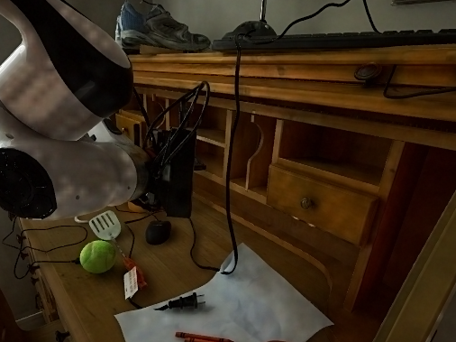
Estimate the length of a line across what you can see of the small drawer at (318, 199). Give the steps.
Real span: about 8.2 cm
Opposite edges: (311, 224), (325, 179)
Span in pixels = sqrt((325 - 311)^2 + (224 - 179)^2) = 47 px
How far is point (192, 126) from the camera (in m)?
0.835
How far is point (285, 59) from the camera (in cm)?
41.6
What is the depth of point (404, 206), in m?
0.486
